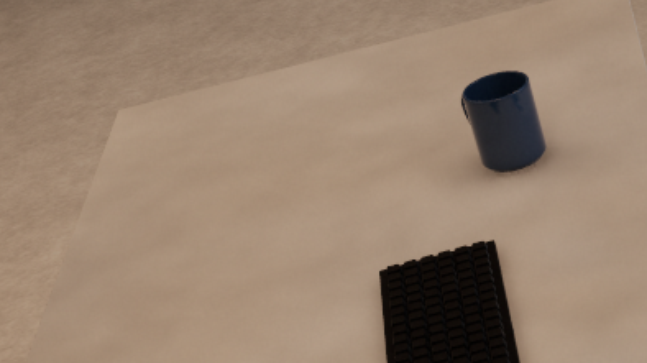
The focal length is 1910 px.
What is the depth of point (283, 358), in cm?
199.1
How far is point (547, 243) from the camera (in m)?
2.054
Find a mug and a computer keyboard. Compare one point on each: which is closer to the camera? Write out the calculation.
Mug: pixel (498, 145), depth ~ 221.4 cm
Computer keyboard: pixel (434, 362), depth ~ 186.2 cm
Compare the depths: 186.2 < 221.4
Closer: computer keyboard
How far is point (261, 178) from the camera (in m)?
2.413
